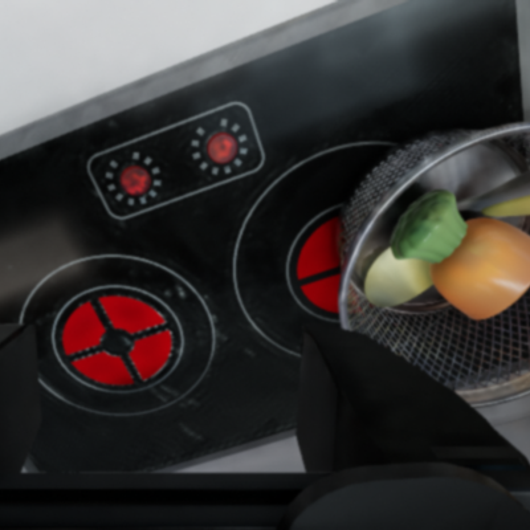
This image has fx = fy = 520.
How does the arm need to move the fingertips, in the gripper frame, to reach the toy vegetable at (460, 249)? (Unit: mm) Number only. Count right and down and forward as positive. Answer: [+103, -11, +87]
How does the arm need to move the fingertips, in the gripper frame, to reach the silver mesh basket at (369, 220)? (Unit: mm) Number only. Positive means right and down and forward. Answer: [+60, -25, +61]
How does the arm need to move the fingertips, in the gripper frame, to reach the point at (191, 383)? (Unit: mm) Number only. Positive means right and down and forward. Answer: [+3, +67, +138]
